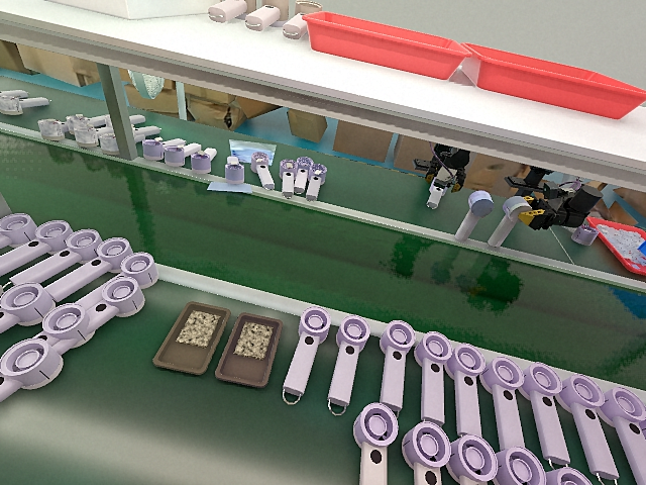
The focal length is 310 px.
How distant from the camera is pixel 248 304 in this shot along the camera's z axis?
28.09 inches

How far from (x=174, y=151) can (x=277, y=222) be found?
481 mm

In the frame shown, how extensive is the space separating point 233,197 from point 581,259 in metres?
1.227

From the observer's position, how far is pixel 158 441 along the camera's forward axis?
0.489 meters

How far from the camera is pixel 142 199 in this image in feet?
3.149

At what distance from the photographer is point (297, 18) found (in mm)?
669

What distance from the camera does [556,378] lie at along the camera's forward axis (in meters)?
0.637

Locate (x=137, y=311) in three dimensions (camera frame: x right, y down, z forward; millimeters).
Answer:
(-384, 143, 647)

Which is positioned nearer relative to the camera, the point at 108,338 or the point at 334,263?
the point at 108,338

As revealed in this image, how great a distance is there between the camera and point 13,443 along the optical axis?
1.502ft

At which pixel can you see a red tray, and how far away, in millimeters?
(348, 39), 556 millimeters

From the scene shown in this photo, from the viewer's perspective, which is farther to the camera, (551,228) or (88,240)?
(551,228)

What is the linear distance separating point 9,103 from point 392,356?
1591mm

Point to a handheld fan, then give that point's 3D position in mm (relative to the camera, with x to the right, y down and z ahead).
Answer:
(512, 207), at (567, -104, 937)

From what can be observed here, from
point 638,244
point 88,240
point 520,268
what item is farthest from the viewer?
point 638,244

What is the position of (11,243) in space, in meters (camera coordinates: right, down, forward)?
(-0.704, 0.001, 0.707)

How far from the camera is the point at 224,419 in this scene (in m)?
0.527

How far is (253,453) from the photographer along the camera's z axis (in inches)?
19.60

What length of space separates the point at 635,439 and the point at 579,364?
19.4 cm
